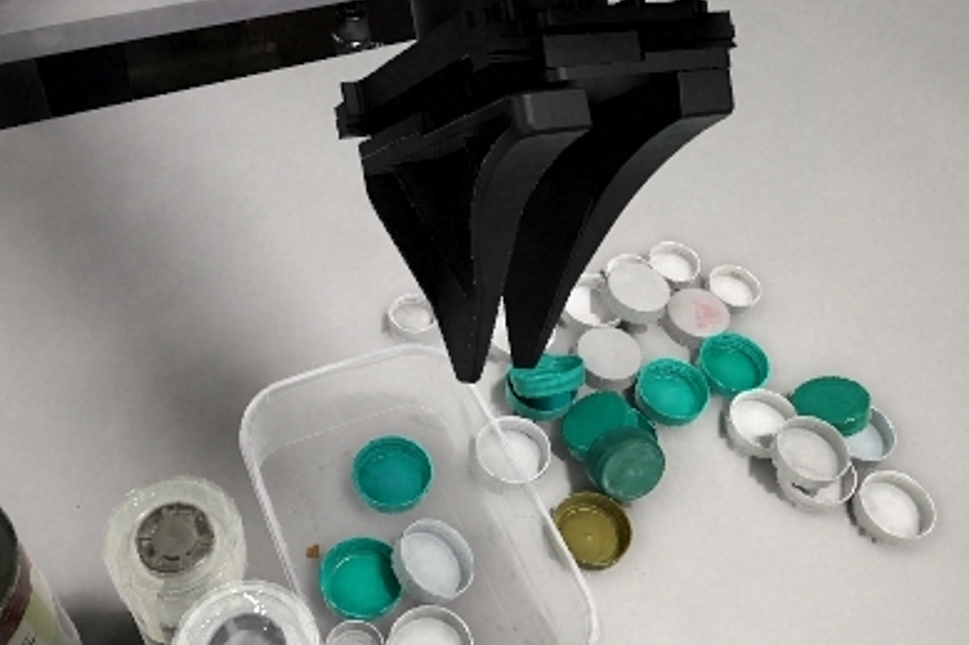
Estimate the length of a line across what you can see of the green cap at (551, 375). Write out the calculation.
True span: about 3.8 cm
Endpoints: (513, 382), (584, 370)
Apparent span = sqrt((584 - 513)^2 + (382 - 370)^2) = 72 px
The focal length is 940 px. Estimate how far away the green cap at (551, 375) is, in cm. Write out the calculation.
Distance from the camera = focal length * true span / apparent span = 940 * 3.8 / 72 = 49.6 cm
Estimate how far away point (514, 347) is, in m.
0.334
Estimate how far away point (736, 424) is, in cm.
53.1
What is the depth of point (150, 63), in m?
1.089
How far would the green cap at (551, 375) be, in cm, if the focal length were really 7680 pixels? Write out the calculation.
Distance from the camera = focal length * true span / apparent span = 7680 * 3.8 / 72 = 405.3 cm
